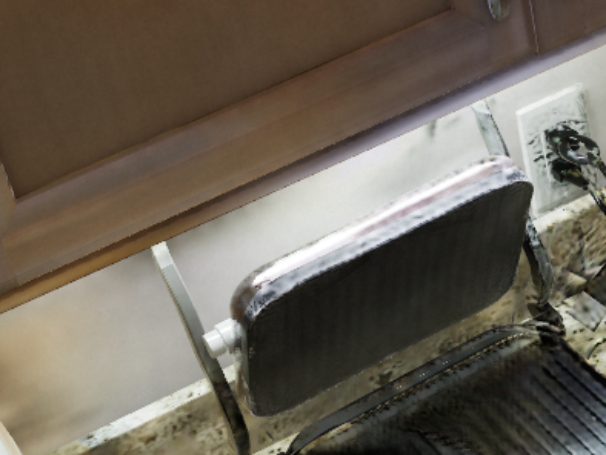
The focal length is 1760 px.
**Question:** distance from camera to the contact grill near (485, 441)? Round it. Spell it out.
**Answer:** One hundred fifty-one centimetres.

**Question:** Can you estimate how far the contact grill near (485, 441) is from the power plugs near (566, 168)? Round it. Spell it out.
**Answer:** Thirty-two centimetres.

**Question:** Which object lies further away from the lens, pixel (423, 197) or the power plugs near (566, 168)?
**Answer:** The power plugs near (566, 168).

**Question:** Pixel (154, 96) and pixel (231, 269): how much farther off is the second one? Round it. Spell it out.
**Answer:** Forty-nine centimetres.

